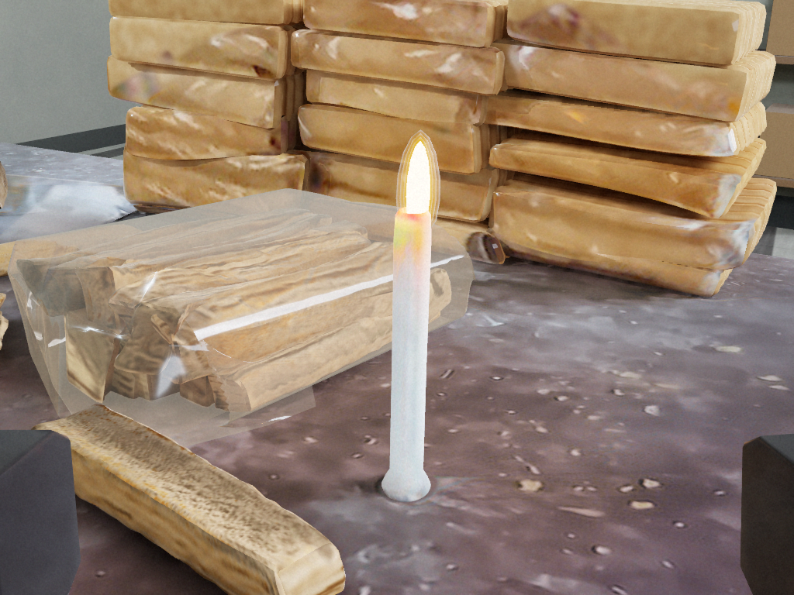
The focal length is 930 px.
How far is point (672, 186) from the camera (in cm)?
71.9
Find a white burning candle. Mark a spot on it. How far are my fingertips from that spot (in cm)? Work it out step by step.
Where the fingertips would meet: at (410, 503), depth ≈ 10.0 cm
White burning candle: at (415, 296), depth ≈ 41.4 cm
Ahead = object depth - fingertip depth = 41.4 - 10.0 = 31.4 cm
Right of the fingertips ≈ 0.7 cm
Down from the fingertips ≈ -2.3 cm
Total distance = sqrt(ahead^2 + right^2 + down^2) = sqrt(31.4^2 + 0.7^2 + (-2.3)^2) = 31.5 cm
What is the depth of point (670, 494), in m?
0.46
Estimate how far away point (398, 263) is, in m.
0.41
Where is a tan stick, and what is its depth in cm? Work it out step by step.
Location: (195, 513)
Edge pixels: (162, 548), (215, 466)
Span in pixels = sqrt((215 - 162)^2 + (548 - 466)^2) = 98 px
Real span ≈ 4.1 cm
Distance from the camera = focal length * real span / span in pixels = 930 * 4.1 / 98 = 38.9 cm
